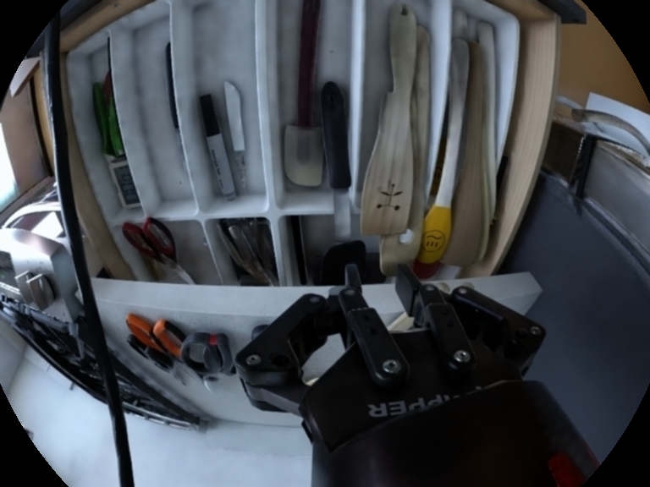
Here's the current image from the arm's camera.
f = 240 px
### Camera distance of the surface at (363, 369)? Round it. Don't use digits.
eight centimetres

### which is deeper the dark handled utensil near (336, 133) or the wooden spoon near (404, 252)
the wooden spoon

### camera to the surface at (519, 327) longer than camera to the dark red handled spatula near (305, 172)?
no

